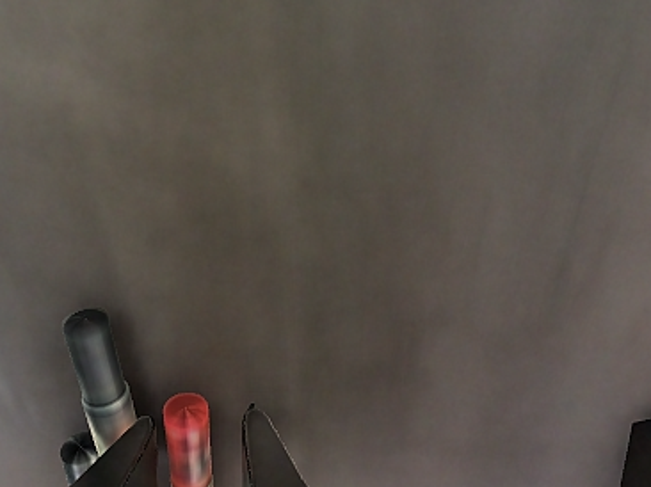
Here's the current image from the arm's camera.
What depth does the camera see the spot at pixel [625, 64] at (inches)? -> around 3.0 in
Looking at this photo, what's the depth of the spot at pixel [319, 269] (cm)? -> around 8.2 cm
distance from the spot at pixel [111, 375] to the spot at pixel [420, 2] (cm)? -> around 7.7 cm
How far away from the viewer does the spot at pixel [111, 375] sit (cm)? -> around 7.5 cm
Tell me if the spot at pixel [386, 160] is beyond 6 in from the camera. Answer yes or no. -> no
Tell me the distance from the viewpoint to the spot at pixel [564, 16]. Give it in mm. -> around 71 mm
